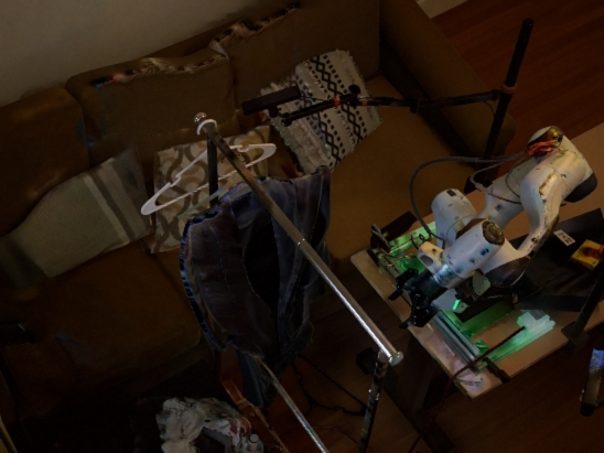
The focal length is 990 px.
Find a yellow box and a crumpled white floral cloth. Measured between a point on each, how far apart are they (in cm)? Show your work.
Yellow box: pixel (581, 258), depth ≈ 299.9 cm
Crumpled white floral cloth: pixel (195, 418), depth ≈ 312.0 cm
Difference across the image ≈ 128.0 cm
Depth difference = 312.0 - 299.9 = 12.1 cm
Straight-line distance = √(difference across the image² + depth difference²) = √(128.0² + 12.1²) = 128.6 cm
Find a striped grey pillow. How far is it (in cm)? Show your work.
Pixel: (60, 246)
Edges: (54, 187), (90, 259)
Apparent span = √((90 - 54)² + (259 - 187)²) = 80 px
Physical span ≈ 28.9 cm
Distance from the camera = focal length · physical span / apparent span = 990 · 28.9 / 80 = 357.6 cm
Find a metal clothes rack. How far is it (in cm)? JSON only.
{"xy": [387, 355], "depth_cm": 198.1}
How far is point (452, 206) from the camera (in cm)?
280.0
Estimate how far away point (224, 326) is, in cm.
271.1
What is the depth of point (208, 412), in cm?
314.5
